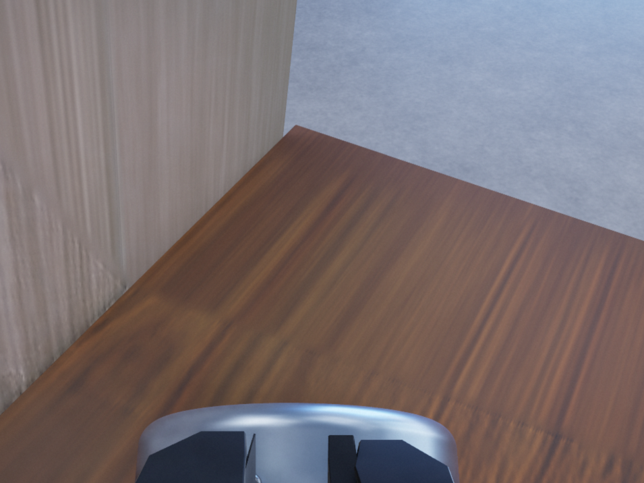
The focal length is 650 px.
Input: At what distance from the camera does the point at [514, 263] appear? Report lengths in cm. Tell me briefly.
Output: It's roughly 33.0 cm from the lens.
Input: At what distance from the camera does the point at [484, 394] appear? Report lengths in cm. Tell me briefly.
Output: It's roughly 27.5 cm from the lens.
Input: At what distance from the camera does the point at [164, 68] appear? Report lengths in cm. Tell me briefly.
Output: It's roughly 28.0 cm from the lens.
